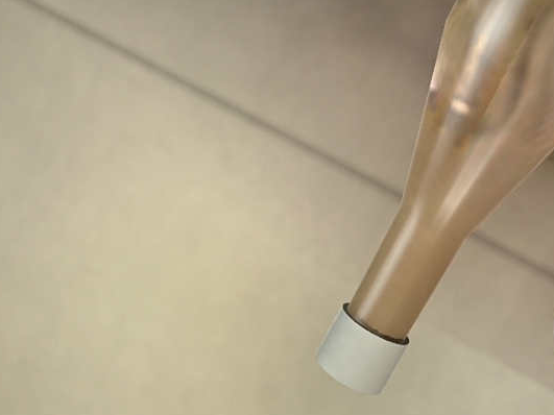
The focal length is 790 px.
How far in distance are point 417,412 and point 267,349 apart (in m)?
0.09

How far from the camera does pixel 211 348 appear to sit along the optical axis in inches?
17.33

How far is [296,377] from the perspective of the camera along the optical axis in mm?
435

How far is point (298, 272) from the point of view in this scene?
426mm

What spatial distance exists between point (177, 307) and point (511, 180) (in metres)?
0.24

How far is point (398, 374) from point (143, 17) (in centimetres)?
23.5

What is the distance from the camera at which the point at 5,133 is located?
0.44 metres

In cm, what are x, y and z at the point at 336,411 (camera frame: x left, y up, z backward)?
(-3.3, -11.2, -43.4)

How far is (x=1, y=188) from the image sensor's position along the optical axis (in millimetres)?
446

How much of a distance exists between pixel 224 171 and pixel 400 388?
15.0 centimetres

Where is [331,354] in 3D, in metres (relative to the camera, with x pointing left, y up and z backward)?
(-0.018, -0.049, -0.266)

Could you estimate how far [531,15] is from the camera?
223 millimetres

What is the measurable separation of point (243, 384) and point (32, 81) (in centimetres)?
20.4

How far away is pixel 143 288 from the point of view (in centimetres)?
44.1

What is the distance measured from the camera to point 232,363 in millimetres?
439

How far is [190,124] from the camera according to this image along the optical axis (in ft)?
1.39

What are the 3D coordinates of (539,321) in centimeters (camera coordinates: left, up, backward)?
(-13.6, -5.9, -40.9)
